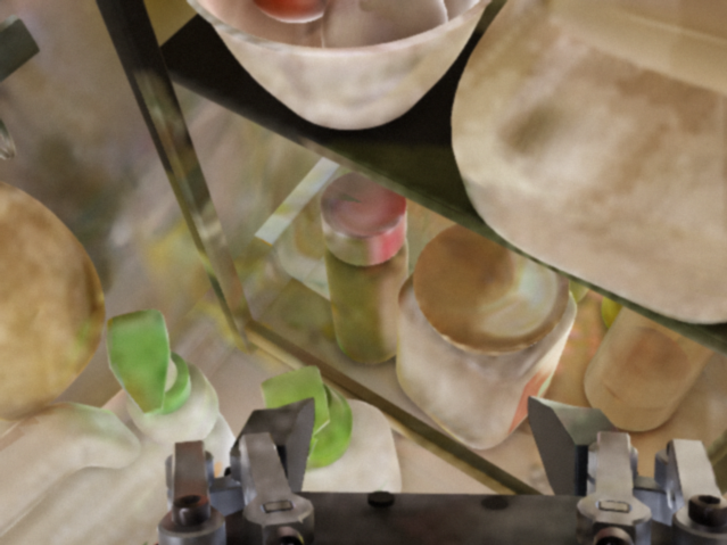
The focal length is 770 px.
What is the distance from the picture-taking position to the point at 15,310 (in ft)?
1.092

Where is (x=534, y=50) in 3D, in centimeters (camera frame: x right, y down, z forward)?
(5.6, -7.3, 25.3)

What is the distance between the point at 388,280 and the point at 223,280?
0.369 feet

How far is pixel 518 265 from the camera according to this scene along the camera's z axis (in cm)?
48.2

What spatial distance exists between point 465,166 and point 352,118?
0.196ft

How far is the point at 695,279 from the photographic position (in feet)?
0.855

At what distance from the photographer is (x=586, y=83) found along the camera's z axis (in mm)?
244

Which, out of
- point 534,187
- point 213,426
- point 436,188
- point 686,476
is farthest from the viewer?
point 213,426

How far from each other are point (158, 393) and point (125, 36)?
16.0 centimetres

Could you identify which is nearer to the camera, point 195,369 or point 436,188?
point 436,188

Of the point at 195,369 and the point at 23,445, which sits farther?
the point at 195,369

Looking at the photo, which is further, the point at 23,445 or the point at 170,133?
the point at 170,133

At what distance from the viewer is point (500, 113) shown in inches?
10.45

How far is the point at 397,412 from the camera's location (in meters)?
0.542

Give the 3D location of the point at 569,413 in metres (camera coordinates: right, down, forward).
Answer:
(0.051, 0.035, 0.189)

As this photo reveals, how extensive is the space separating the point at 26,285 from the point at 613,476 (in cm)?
28.2

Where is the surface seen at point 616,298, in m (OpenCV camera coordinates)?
(0.100, 0.010, 0.302)

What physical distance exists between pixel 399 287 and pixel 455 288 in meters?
0.065

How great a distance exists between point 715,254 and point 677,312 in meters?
0.039

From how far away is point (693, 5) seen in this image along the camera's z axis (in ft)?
0.819

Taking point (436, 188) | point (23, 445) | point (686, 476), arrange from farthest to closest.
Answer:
point (23, 445), point (436, 188), point (686, 476)

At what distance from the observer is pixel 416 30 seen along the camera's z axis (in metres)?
0.312

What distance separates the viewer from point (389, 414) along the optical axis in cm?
54.2
